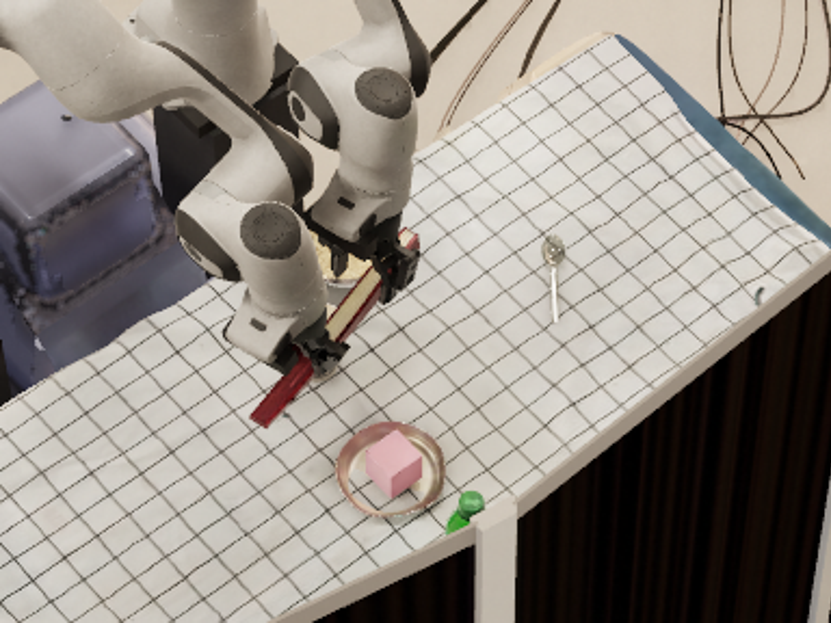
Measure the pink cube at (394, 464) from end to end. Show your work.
Real size: about 7.0 cm
Endpoints: (374, 444), (413, 483)
Apparent size = sqrt((413 - 374)^2 + (483 - 444)^2) = 55 px
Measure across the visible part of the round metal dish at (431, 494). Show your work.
Real size: about 13.4 cm
Endpoints: (335, 469), (445, 469)
Apparent size = 445 - 335 = 110 px
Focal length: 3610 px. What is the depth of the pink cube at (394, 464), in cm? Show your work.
Depth = focal length * real size / apparent size = 3610 * 7.0 / 55 = 459.5 cm
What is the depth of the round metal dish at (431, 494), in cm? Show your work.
Depth = focal length * real size / apparent size = 3610 * 13.4 / 110 = 439.8 cm
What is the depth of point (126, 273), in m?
4.801
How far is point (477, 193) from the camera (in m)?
4.688
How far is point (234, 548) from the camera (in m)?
4.375
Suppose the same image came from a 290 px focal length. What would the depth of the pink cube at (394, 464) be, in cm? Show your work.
Depth = focal length * real size / apparent size = 290 * 7.0 / 55 = 36.9 cm
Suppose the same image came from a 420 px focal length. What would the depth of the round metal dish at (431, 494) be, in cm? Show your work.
Depth = focal length * real size / apparent size = 420 * 13.4 / 110 = 51.2 cm
